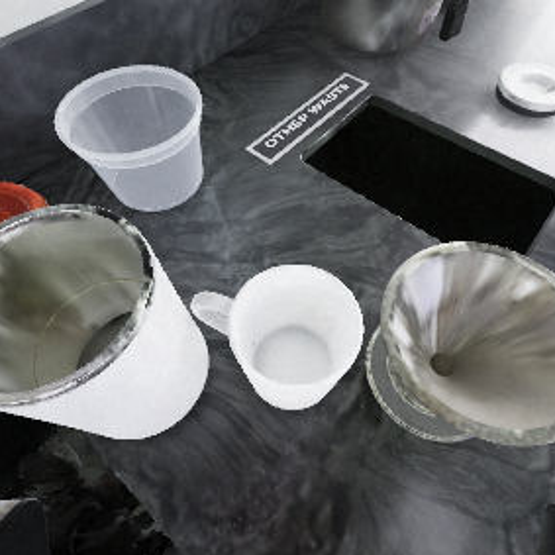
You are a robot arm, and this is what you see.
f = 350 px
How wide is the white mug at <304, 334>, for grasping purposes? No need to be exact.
0.07 metres.
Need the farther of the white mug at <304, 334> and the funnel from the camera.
The white mug.
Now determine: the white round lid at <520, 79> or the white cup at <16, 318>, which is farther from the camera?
The white round lid.
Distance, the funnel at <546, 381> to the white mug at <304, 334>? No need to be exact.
0.15 metres.
